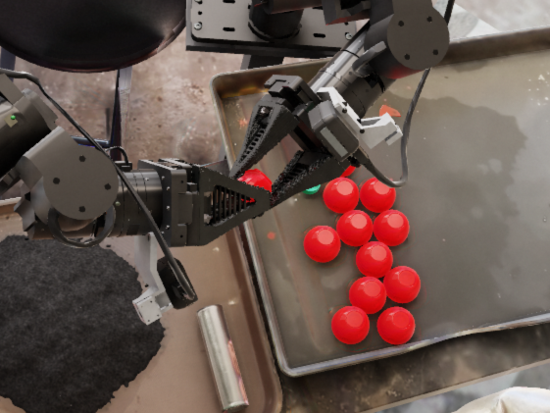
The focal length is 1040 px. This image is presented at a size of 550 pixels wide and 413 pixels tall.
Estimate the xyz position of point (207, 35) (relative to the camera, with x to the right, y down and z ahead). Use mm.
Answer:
(-80, -203, 1239)

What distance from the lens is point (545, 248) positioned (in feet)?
3.966

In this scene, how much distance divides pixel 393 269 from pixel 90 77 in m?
0.726

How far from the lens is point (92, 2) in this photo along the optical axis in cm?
128.0

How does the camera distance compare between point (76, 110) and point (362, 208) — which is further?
point (76, 110)

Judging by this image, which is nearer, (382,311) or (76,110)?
(382,311)

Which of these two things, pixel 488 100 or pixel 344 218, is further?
pixel 488 100

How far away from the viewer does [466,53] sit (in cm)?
128.4

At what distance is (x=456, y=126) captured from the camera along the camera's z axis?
125.7 cm

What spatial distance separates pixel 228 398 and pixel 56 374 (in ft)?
0.576

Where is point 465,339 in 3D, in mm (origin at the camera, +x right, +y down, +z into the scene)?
(212, 149, 1160)

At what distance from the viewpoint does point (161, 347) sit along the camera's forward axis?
109.9 cm

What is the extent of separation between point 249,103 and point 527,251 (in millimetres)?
368

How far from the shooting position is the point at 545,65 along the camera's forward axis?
131.0cm

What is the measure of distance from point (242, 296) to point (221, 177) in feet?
0.910

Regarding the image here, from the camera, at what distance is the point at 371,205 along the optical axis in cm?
118.9

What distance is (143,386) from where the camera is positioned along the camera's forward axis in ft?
3.545
